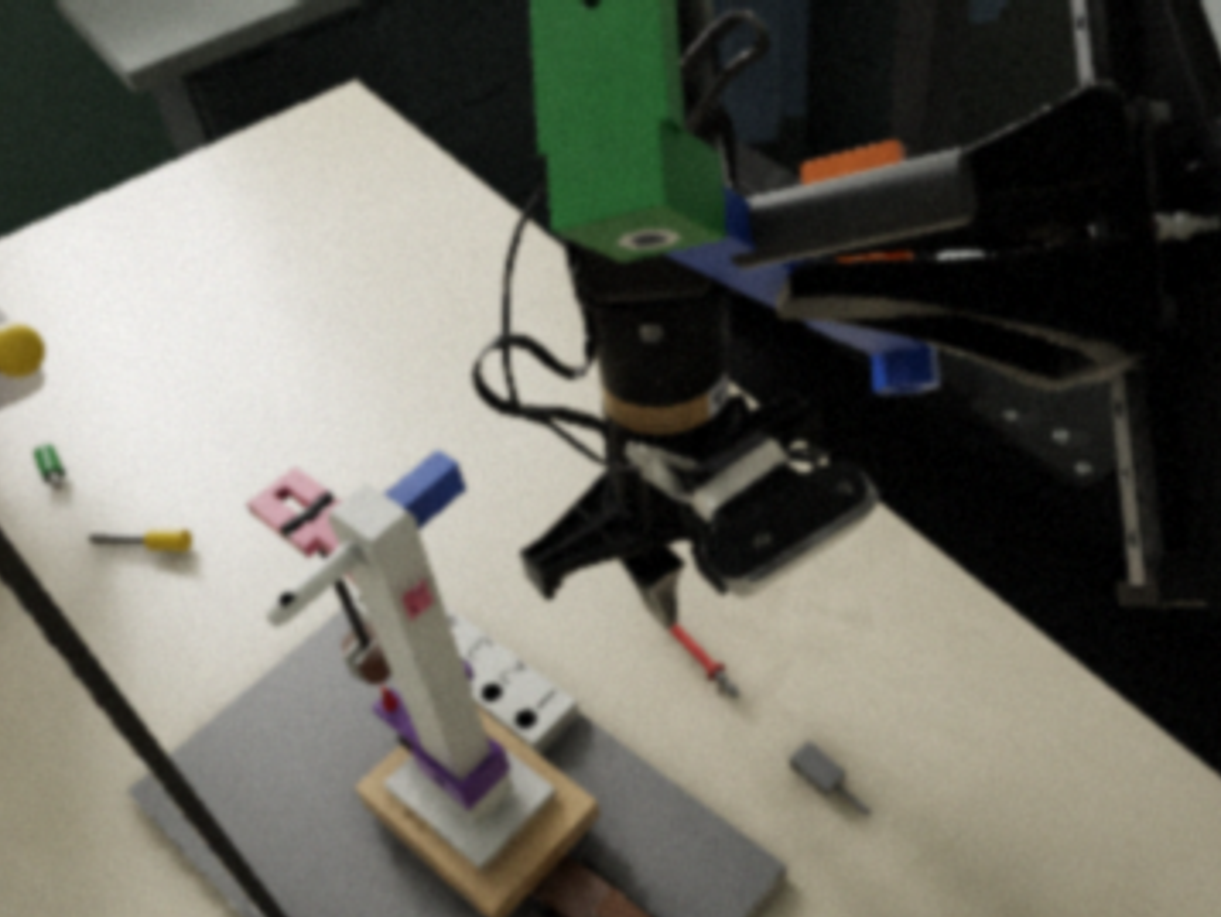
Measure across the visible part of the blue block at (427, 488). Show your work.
Real span ~ 2.7 cm
Edge pixels: (403, 509), (457, 464)
Apparent span = sqrt((457 - 403)**2 + (509 - 464)**2) = 70 px
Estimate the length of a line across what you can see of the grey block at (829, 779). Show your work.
Real span ~ 4.7 cm
Edge pixels: (797, 751), (868, 814)
Apparent span = sqrt((868 - 797)**2 + (814 - 751)**2) = 95 px
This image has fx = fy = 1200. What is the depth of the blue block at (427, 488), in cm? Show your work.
Depth = focal length * real span / apparent span = 1200 * 2.7 / 70 = 46.3 cm
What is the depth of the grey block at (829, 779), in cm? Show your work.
Depth = focal length * real span / apparent span = 1200 * 4.7 / 95 = 59.4 cm
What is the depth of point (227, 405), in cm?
86.5
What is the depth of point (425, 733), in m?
0.540
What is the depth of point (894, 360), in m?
0.359
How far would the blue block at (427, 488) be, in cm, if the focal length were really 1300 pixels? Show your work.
Depth = focal length * real span / apparent span = 1300 * 2.7 / 70 = 50.1 cm
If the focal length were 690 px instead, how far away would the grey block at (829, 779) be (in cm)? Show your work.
Depth = focal length * real span / apparent span = 690 * 4.7 / 95 = 34.1 cm
